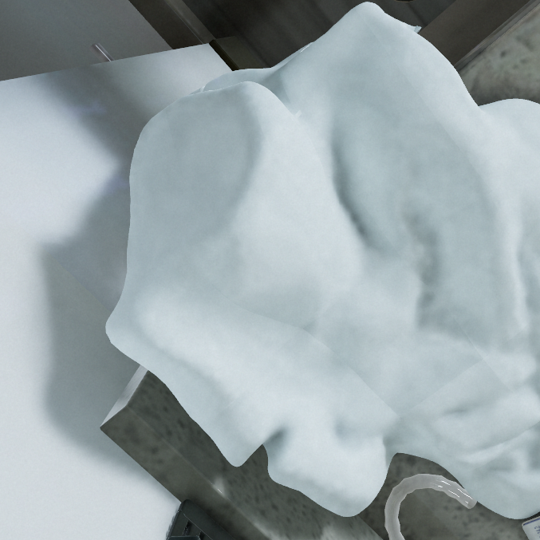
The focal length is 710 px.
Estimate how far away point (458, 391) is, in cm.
34.6
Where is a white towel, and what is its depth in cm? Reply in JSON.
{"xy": [324, 238], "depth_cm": 29.4}
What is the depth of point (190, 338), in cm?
27.9
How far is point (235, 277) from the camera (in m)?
0.28
